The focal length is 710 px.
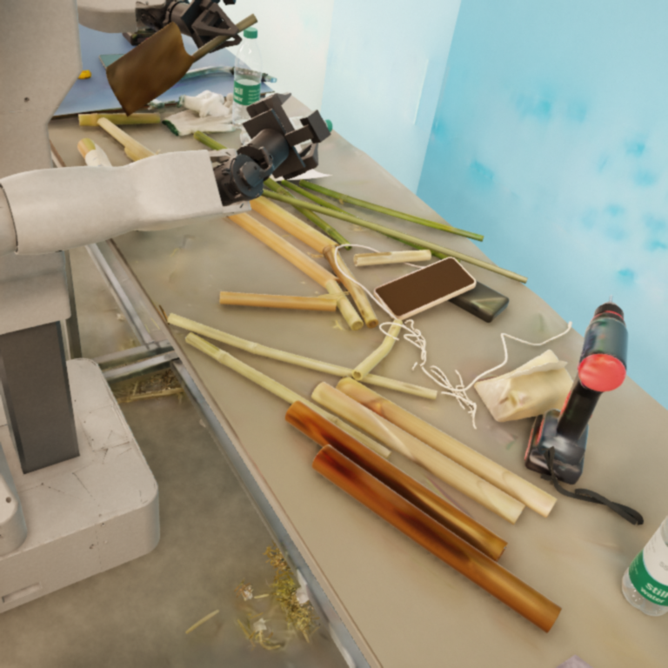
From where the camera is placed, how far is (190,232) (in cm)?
131.4

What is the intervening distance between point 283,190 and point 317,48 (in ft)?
4.71

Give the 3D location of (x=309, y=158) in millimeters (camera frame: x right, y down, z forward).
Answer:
(-40, -284, 1154)

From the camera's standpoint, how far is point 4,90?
101.0 centimetres

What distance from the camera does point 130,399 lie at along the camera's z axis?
205.8 cm

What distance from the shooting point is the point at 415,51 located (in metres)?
2.16

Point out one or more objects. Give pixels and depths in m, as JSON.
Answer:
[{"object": "black power bank", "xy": [475, 303], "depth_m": 1.228}, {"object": "brown bamboo tube", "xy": [364, 481], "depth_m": 0.890}, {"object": "cordless drill", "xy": [548, 443], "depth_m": 0.957}, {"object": "cleaver", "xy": [126, 79], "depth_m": 1.348}, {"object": "long pale bamboo stick", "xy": [254, 350], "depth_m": 1.080}]

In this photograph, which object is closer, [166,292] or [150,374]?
[166,292]

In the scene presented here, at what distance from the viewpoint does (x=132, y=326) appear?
2254mm

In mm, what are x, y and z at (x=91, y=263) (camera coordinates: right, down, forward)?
(-857, -251, 2522)

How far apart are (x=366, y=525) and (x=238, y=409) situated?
24.8cm

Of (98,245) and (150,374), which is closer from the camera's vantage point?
(150,374)

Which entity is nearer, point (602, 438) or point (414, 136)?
point (602, 438)

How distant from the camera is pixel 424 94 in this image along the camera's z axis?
217.8 centimetres

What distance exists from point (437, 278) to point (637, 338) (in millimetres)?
737

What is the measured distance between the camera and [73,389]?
68.79 inches

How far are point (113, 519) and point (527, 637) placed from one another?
97.9cm

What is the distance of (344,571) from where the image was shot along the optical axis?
0.83m
